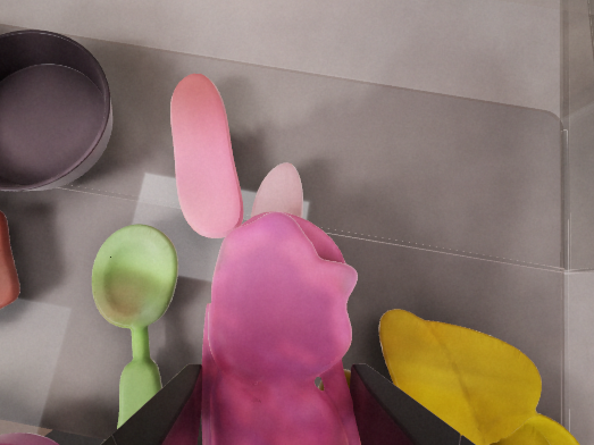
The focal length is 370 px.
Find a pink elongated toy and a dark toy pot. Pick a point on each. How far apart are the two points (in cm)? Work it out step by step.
Pink elongated toy: pixel (210, 171), depth ≈ 14.2 cm
Dark toy pot: pixel (3, 139), depth ≈ 15.3 cm
Difference across the image ≈ 8.9 cm
Depth difference = 15.3 - 14.2 = 1.1 cm
Straight-line distance = √(difference across the image² + depth difference²) = √(8.9² + 1.1²) = 9.0 cm
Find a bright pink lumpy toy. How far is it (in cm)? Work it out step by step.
Position in the image: (281, 282)
Opposite edges: (204, 328), (350, 328)
Apparent size = 350 - 204 = 146 px
Physical size ≈ 4.0 cm
Depth = focal length × physical size / apparent size = 370 × 4.0 / 146 = 10.1 cm
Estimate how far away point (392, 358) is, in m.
0.128
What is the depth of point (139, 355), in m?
0.132
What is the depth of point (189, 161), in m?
0.143
